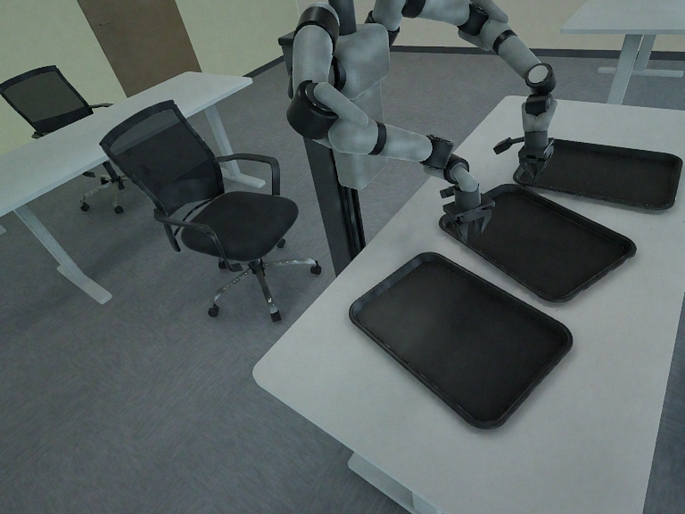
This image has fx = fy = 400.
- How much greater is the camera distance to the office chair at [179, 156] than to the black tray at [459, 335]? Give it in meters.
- Approximately 0.99 m.
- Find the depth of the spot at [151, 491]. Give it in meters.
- Approximately 1.45 m.
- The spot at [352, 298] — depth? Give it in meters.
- Approximately 1.00 m.
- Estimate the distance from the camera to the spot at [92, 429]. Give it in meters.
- Approximately 1.67 m.
